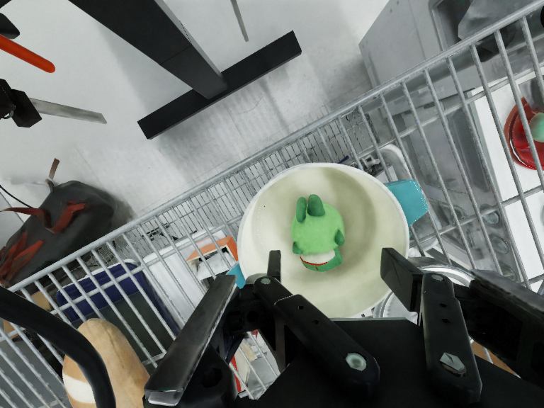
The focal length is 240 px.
Input: Depth estimate for the green plush toy at (322,224), please.
a) 81.8 centimetres
b) 19.1 centimetres
c) 39.5 centimetres
Output: b)
Input: Compute the depth of point (35,6) in camera coordinates.
a) 46.1 centimetres
b) 85.0 centimetres
Output: b)
Input: Which is the closer of the two, point (234,301) or point (13,101)?
a) point (13,101)
b) point (234,301)
Output: b)
Input: I'd like the distance from the camera to point (346,236).
a) 22.8 centimetres
b) 6.9 centimetres
c) 15.3 centimetres
d) 10.3 centimetres
Output: a)
Input: Point (346,236) and the green plush toy at (322,224): distance?
a) 2.3 centimetres
b) 5.0 centimetres
Output: b)
Input: Does the gap between the lens and point (314,74) exceed 120 centimetres?
a) Yes
b) No
Output: b)
Input: At what distance from the camera does point (295,252) appear?
a) 10.8 centimetres
b) 5.6 centimetres
c) 21.0 centimetres
d) 2.9 centimetres
Output: c)
